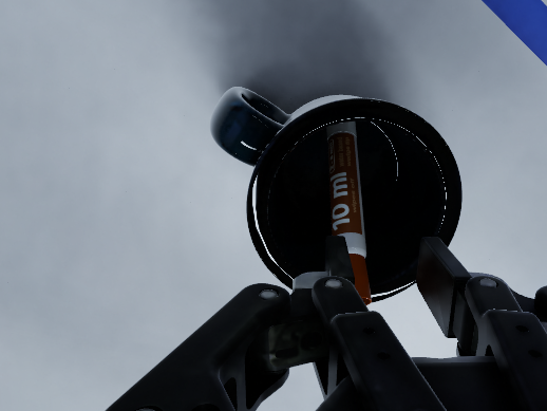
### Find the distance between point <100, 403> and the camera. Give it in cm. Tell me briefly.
Roughly 36.1 centimetres from the viewpoint.

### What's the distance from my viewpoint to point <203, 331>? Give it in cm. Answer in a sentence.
Its depth is about 10.2 centimetres.

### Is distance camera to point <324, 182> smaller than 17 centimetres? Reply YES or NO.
NO.

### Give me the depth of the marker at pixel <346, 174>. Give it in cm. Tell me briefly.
23.4 centimetres.

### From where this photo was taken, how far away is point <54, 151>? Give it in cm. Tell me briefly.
Estimated at 30.0 centimetres.

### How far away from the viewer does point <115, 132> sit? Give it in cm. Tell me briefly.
29.4 centimetres, roughly.

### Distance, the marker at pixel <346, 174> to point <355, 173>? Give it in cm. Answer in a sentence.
My estimate is 0.6 centimetres.

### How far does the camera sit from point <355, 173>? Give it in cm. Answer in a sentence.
That's 23.6 centimetres.

